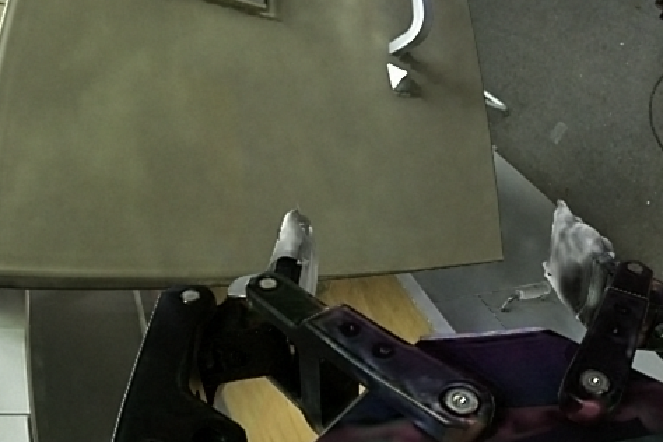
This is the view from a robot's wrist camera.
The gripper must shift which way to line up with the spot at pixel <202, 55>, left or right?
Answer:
left
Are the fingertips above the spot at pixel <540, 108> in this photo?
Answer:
No.
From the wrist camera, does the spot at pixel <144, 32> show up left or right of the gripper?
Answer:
left
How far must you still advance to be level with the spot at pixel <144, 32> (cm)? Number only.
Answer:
4.0
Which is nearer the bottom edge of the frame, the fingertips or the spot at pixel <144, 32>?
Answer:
The fingertips.
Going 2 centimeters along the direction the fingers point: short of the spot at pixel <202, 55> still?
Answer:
Yes.
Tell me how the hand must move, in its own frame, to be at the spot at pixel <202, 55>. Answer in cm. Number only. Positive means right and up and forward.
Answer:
-9.4, 6.0, 5.3
